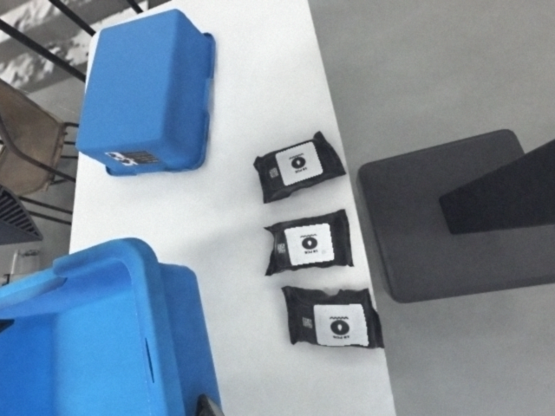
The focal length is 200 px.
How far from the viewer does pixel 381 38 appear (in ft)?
3.789

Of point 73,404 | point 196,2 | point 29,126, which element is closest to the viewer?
point 73,404

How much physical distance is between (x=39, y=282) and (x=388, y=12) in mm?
1838

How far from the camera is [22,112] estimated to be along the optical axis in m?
1.209

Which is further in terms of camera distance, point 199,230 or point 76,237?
point 76,237

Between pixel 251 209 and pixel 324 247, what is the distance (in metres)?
0.148

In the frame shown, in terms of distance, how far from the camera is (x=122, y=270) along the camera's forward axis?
0.180 m

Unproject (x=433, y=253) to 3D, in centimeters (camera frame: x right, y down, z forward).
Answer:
(57.3, 16.7, 66.0)

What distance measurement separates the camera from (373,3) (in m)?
1.216

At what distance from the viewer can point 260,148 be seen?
38.1cm

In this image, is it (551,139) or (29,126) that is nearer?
(551,139)

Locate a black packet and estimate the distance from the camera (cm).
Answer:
(360,320), 24.0 cm

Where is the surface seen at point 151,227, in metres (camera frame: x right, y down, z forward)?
(-0.238, 0.039, 0.425)

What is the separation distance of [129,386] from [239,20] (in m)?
0.641

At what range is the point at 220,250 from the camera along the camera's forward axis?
36.7 centimetres

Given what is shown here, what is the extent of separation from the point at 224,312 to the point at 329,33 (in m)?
1.666

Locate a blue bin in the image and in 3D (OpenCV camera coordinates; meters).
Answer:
(142,59), at (-0.237, -0.270, 0.400)

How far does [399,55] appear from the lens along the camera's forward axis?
1099mm

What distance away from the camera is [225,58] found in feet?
1.476

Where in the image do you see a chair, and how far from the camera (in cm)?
[39,159], 118.4 cm
